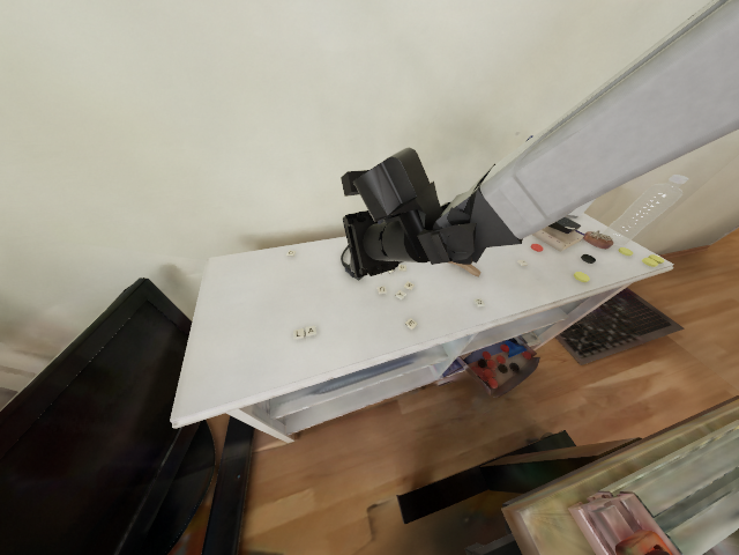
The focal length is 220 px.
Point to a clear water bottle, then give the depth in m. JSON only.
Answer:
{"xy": [652, 207], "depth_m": 0.570}

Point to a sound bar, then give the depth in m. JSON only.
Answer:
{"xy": [225, 538], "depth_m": 0.615}

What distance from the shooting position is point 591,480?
0.210 metres

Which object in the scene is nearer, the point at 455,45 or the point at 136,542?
the point at 455,45

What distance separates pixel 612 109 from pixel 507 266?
0.518m

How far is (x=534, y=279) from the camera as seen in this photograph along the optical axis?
0.549m

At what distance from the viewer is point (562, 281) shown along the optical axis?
0.549m

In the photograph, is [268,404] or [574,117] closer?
[574,117]

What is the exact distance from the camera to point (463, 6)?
16.30 inches

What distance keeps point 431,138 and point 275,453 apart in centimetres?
111.6

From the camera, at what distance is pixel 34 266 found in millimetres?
536

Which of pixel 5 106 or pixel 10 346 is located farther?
pixel 10 346

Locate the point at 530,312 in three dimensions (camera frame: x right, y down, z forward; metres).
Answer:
(0.360, 0.079, 0.488)

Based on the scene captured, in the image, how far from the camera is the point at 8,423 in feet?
1.149

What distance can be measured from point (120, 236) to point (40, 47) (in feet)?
1.134

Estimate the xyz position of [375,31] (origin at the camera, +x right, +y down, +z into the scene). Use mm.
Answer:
(12, -457, 407)

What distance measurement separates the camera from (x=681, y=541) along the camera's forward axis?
160 mm

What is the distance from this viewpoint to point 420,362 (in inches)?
27.54

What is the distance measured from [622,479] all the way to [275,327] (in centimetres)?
48.3
